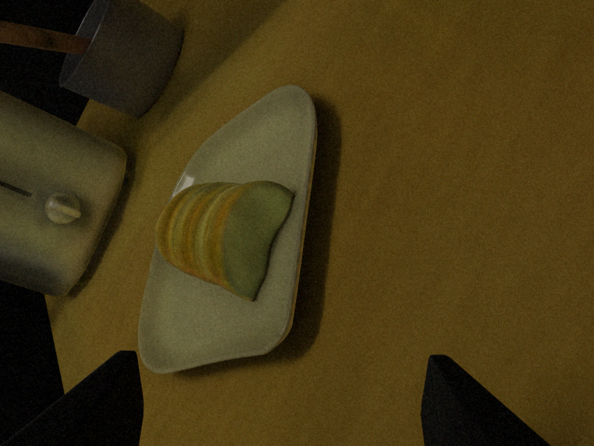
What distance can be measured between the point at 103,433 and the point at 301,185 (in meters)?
0.214

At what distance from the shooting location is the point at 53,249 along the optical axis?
48.3cm

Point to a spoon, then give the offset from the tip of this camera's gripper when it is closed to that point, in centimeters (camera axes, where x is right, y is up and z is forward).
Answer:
[52,38], offset (-17.7, 16.3, 35.2)

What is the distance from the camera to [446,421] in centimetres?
9.5

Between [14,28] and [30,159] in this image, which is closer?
[14,28]

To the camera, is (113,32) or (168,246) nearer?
(168,246)

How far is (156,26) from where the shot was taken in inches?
21.12

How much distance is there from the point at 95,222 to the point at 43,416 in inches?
17.04

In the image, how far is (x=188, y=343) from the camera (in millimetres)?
323

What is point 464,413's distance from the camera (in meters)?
0.086

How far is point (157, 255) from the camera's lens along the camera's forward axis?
376 mm

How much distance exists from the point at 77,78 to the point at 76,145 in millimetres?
66

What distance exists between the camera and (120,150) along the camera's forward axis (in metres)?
0.523

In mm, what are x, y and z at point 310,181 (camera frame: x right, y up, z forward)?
(6, 18, 272)

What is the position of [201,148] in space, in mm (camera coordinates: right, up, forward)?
(-58, 45, 381)

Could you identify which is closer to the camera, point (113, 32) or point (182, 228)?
point (182, 228)

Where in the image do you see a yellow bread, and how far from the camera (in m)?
(203,229), 0.293 m

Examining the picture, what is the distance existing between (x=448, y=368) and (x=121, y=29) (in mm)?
482

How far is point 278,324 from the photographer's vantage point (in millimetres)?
264
